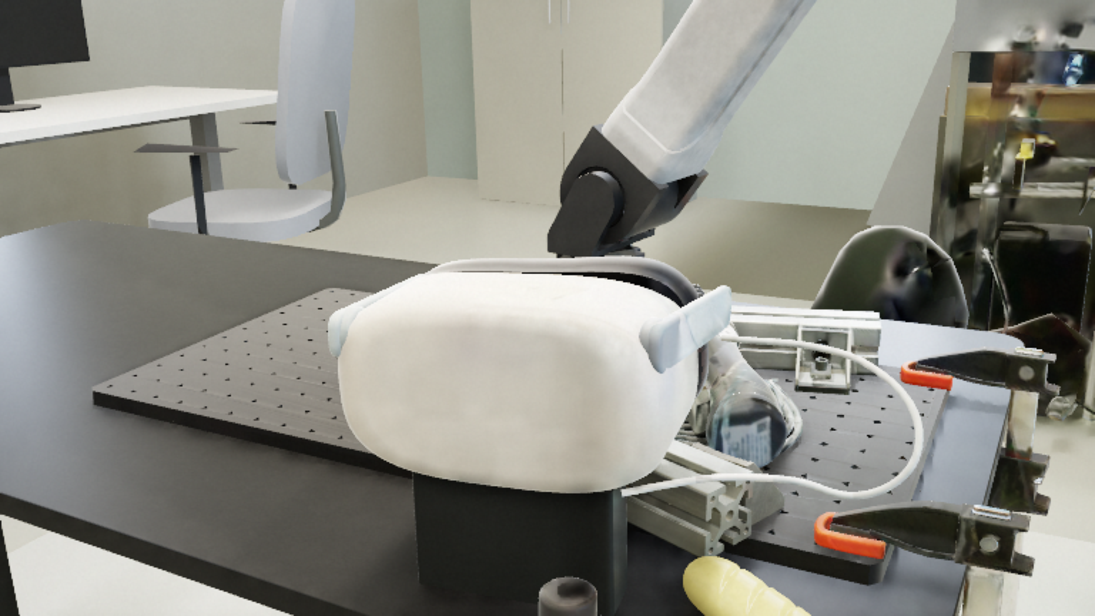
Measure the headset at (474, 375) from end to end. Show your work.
Physical size ≈ 18.8 cm
Endpoints: (338, 375), (706, 375)
Apparent size = 706 − 338 = 368 px
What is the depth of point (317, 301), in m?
1.014
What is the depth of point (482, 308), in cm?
49.0
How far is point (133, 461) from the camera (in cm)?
71.3
